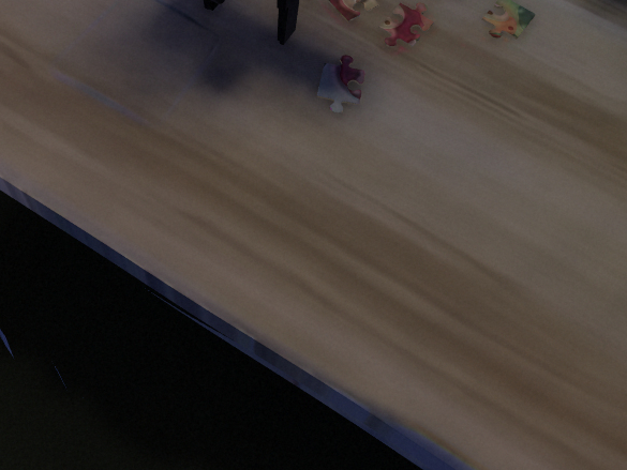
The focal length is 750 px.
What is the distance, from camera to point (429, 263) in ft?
1.523

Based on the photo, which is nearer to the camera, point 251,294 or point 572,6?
point 251,294

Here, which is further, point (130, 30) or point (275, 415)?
point (275, 415)

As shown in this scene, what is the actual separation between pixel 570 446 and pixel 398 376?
10.0 cm

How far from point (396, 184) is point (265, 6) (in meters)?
0.172

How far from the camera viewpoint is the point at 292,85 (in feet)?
1.697

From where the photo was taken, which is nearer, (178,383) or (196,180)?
(196,180)

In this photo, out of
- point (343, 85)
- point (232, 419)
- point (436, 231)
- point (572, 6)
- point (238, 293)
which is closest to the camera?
point (238, 293)

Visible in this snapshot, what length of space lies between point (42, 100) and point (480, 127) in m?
0.296

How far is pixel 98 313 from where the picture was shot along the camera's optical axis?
47.05 inches

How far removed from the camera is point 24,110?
0.488m

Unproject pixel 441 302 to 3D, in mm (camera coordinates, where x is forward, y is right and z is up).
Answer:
(453, 76, -40)

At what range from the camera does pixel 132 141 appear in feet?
1.589

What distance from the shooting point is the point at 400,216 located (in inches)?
18.80

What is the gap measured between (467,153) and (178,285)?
21.0 cm

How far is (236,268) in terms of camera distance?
1.478 ft

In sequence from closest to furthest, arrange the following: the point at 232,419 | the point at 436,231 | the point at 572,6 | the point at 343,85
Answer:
the point at 436,231, the point at 343,85, the point at 572,6, the point at 232,419

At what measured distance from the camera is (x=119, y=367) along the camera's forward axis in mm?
1158

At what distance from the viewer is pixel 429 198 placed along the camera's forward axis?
48.6 cm

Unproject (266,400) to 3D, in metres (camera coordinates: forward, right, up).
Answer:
(1.158, -0.073, -0.256)

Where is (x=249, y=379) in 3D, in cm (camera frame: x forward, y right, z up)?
(117.0, -10.0, -22.6)

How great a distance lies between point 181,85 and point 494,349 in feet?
0.874

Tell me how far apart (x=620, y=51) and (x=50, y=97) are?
1.332 ft
